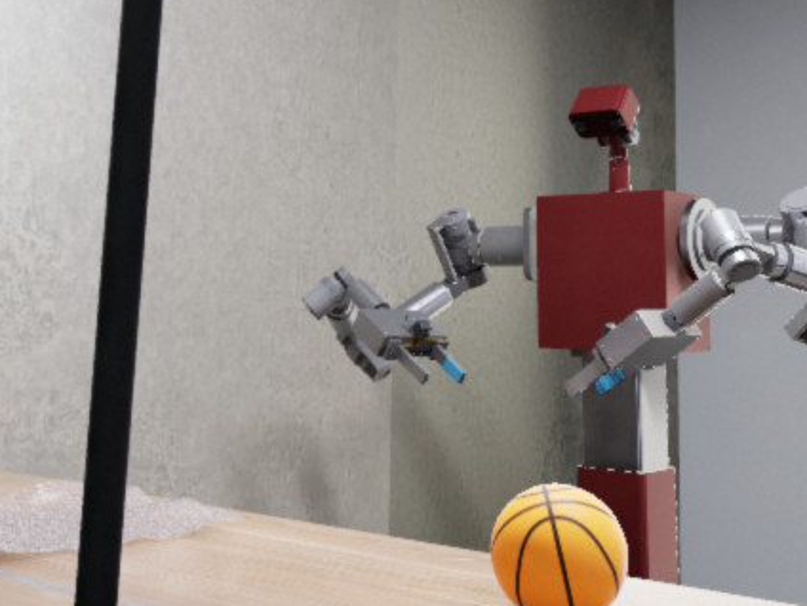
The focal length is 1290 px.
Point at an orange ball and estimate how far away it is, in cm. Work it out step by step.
Position in the image: (533, 565)
Opposite edges: (491, 554), (628, 554)
Size in the image = 628 - 491 = 137 px
Physical size ≈ 11.8 cm
Depth = focal length · physical size / size in the image = 1290 · 11.8 / 137 = 111.1 cm
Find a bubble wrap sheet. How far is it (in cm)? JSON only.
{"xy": [48, 509], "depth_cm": 170.5}
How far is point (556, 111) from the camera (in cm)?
364.7
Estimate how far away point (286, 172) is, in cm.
284.3
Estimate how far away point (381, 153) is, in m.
3.082
